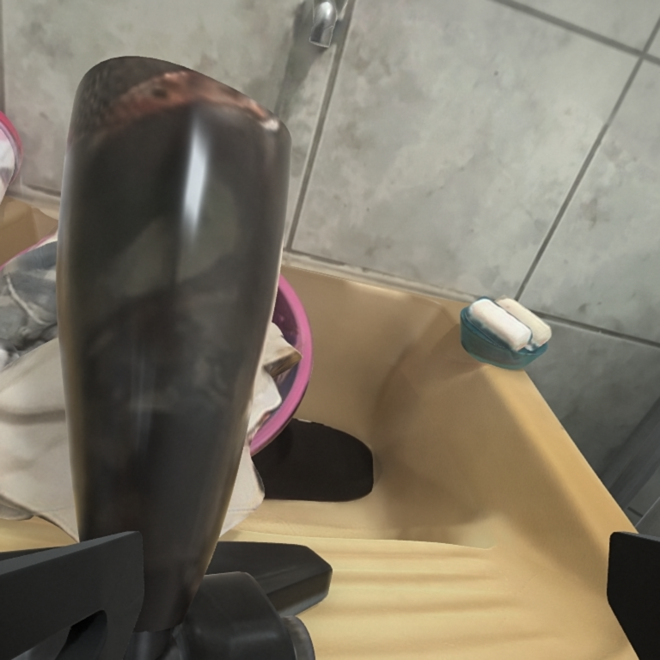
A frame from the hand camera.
Operator: Relative to the gripper, where exactly is the dark vacuum dust cup at (196, 180): left/right, above/below, ahead/behind?
Robot: 0.058 m left, then 0.092 m up, then 0.093 m forward
Operator: How far is the white soap bar at (505, 326) displaced sideways from the gripper fingers?
Robot: 0.171 m right
Operator: From the wrist camera's point of view, how high or low is the white soap bar at (505, 326) relative to the gripper's aim?
Robot: 0.013 m up
Operator: Determine if the spot at pixel (29, 328) is positioned left of the end effector. Reply YES or NO.
Robot: YES
Operator: How distant is the spot at pixel (261, 184) from the gripper fingertips?
Robot: about 0.153 m
